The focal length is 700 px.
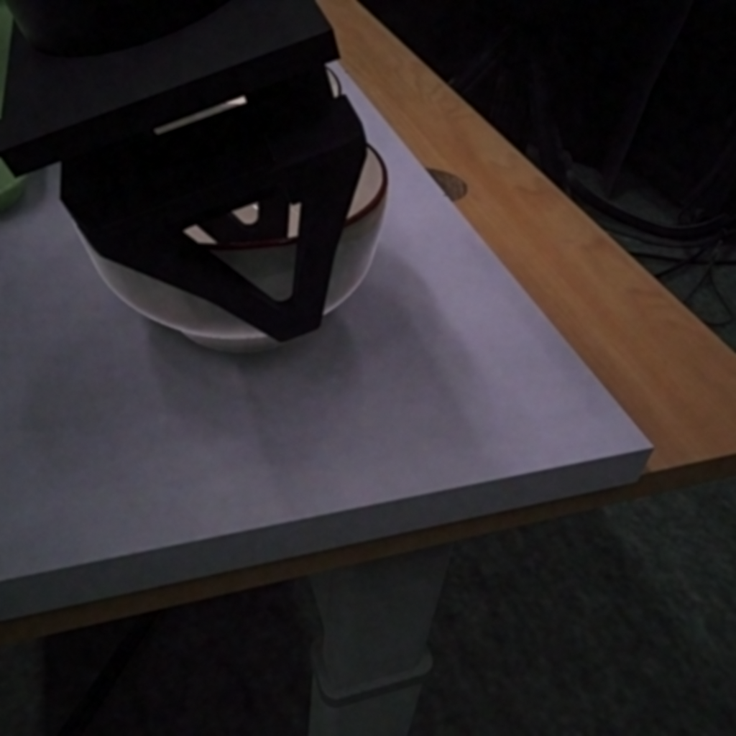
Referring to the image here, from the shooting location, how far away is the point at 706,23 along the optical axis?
162.1cm

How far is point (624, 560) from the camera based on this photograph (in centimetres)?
96.2

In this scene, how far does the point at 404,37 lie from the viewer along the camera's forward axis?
1.758 metres

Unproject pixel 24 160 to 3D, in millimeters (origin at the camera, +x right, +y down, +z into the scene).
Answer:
(-63, -38, 129)

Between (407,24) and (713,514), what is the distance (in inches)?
52.83

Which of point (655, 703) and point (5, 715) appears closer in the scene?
point (5, 715)

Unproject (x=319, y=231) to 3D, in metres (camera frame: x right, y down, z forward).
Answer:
(-0.013, -0.035, 0.182)

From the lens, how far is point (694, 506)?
1.048 meters

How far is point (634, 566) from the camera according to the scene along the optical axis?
95.7 centimetres

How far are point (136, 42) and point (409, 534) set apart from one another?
0.178 metres

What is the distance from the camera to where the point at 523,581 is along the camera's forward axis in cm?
92.4

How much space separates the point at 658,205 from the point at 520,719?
1426 millimetres

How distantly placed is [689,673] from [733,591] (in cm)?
15.3

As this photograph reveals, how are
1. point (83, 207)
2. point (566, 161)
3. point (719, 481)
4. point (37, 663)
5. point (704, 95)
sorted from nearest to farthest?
point (83, 207) < point (37, 663) < point (719, 481) < point (704, 95) < point (566, 161)

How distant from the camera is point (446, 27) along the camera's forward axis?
177.5 cm

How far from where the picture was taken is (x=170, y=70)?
5.19 inches

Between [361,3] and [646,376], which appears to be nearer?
[646,376]

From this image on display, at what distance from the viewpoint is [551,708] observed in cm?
80.0

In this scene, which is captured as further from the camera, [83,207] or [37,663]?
[37,663]

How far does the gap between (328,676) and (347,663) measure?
0.101 ft

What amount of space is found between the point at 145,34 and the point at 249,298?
76mm

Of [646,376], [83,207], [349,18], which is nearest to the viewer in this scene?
[83,207]

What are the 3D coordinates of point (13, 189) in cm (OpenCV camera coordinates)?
(-17.0, -8.6, 33.7)
